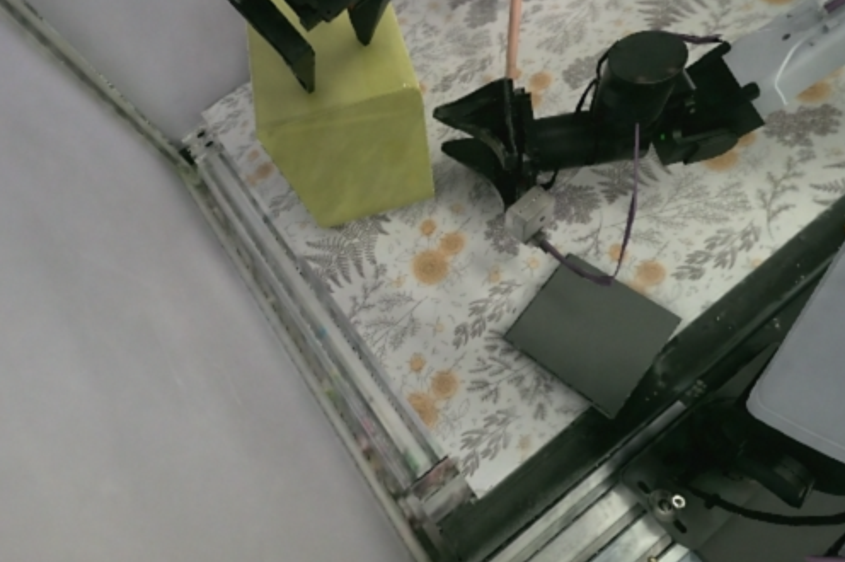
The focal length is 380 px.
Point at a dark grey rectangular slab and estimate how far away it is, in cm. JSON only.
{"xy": [580, 329], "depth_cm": 40.4}
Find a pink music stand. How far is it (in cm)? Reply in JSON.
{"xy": [511, 58], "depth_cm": 49.1}
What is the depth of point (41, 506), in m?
0.130
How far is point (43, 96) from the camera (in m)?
0.375
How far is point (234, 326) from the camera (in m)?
0.413
